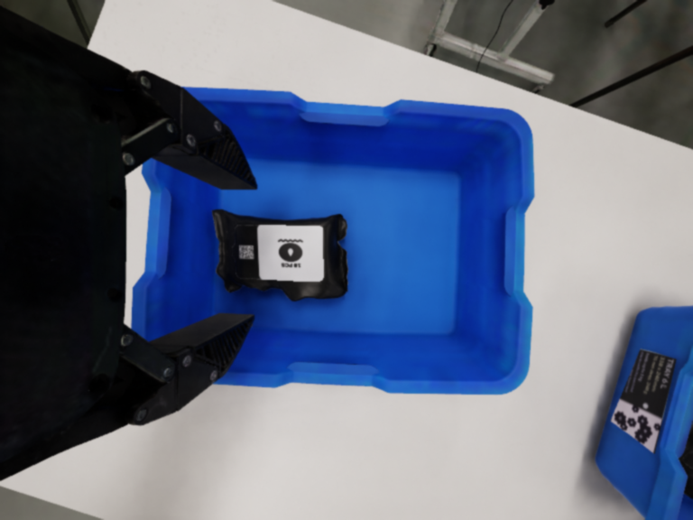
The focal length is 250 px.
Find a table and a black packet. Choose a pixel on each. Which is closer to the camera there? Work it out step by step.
Table: at (439, 37), depth ≈ 97.3 cm
Black packet: at (299, 256), depth ≈ 24.2 cm
Comparison: 24.2 < 97.3
Answer: black packet
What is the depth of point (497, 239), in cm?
23.1
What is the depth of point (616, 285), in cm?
29.1
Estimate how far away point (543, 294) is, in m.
0.287
